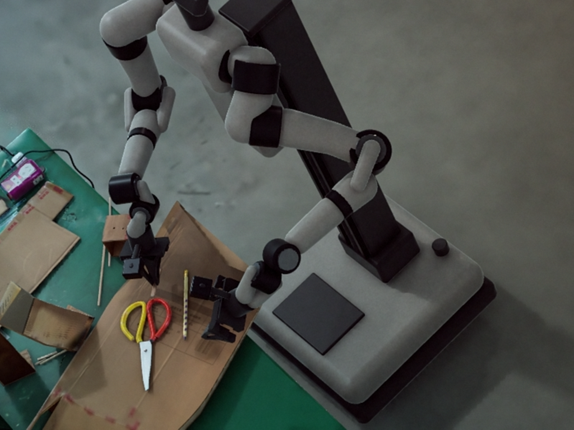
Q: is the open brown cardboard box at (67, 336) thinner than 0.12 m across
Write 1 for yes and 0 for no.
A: 1
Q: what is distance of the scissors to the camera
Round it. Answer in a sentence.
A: The scissors is at a depth of 4.4 m.
